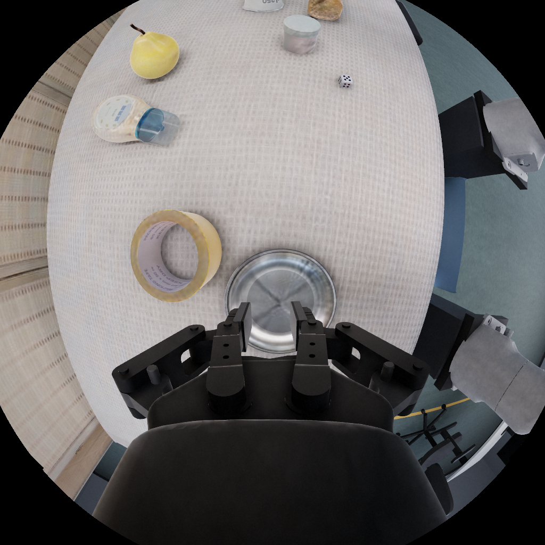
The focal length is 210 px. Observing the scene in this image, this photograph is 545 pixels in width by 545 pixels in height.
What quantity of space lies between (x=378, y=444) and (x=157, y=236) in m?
0.267

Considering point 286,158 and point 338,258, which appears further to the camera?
point 338,258

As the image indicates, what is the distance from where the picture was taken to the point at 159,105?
0.202m

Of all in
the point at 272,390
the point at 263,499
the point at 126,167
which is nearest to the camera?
the point at 263,499

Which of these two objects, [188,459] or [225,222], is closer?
[188,459]

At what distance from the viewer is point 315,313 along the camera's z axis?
26.4 cm

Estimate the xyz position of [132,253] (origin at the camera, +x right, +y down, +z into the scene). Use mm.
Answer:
(-153, -21, 193)

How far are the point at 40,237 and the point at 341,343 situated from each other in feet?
2.093

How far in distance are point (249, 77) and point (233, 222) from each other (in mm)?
215

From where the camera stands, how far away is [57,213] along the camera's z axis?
0.745 feet

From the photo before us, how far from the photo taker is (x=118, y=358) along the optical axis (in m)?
0.285

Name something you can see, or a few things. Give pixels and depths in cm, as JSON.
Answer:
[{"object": "small jar", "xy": [298, 46], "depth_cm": 16.7}, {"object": "yellow pear", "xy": [165, 64], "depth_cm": 15.7}, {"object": "squeeze bottle", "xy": [112, 123], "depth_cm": 16.8}]

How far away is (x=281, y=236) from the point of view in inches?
9.69

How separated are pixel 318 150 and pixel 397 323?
27.0cm

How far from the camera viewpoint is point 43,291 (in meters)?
0.288

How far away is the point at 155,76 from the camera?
0.567 feet

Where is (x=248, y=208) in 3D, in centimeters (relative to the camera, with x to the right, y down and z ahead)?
(-2.9, -7.5, 23.9)

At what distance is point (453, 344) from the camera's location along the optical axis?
0.960 feet
